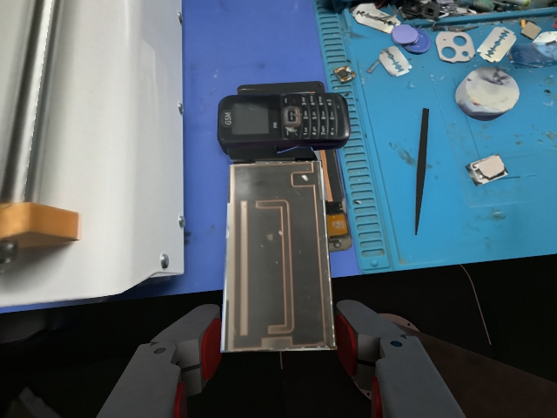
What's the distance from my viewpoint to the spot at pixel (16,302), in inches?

It's 4.1 inches away.

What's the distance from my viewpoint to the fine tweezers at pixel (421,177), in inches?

It's 8.9 inches away.

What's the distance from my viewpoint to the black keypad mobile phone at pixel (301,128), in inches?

It's 8.7 inches away.

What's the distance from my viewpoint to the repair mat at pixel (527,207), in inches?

It's 8.7 inches away.

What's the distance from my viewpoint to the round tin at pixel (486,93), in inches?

It's 9.2 inches away.

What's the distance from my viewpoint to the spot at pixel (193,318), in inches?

It's 7.1 inches away.

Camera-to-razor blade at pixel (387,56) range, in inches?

10.2 inches from the camera.

